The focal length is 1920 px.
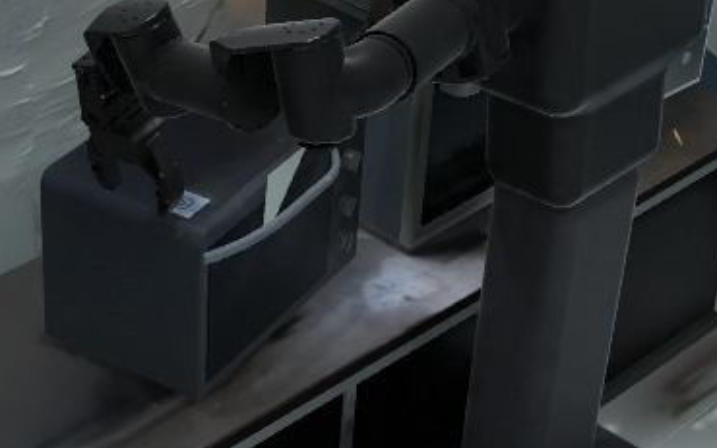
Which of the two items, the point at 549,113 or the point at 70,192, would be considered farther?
the point at 70,192

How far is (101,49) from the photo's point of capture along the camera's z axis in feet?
7.333

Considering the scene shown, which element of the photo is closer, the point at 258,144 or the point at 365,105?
the point at 365,105

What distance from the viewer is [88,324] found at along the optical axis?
2646 millimetres

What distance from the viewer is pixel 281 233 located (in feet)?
8.674

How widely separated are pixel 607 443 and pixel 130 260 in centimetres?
87.9

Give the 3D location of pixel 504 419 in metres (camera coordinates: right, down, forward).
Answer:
(0.208, 0.278, 2.728)

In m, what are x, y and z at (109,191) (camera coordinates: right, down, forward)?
(-0.319, -0.042, 2.467)

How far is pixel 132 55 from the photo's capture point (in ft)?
7.184

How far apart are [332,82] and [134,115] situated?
0.395m

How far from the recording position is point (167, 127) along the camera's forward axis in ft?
8.758

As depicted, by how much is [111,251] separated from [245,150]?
234 mm

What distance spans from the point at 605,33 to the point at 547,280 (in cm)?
39.0

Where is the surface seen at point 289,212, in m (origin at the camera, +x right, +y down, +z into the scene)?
(-0.092, -0.015, 2.563)

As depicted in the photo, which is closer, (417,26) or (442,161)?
(417,26)

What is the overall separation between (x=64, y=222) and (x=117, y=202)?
100 millimetres

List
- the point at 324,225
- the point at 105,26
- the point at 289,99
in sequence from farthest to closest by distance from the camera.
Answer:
1. the point at 324,225
2. the point at 105,26
3. the point at 289,99

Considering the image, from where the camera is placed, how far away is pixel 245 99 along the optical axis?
2081 mm

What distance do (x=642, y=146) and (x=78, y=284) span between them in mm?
783

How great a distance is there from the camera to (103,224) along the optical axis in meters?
2.536

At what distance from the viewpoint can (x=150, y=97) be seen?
2.219m

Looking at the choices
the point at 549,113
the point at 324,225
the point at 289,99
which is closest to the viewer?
the point at 289,99

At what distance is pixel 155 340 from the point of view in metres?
2.589
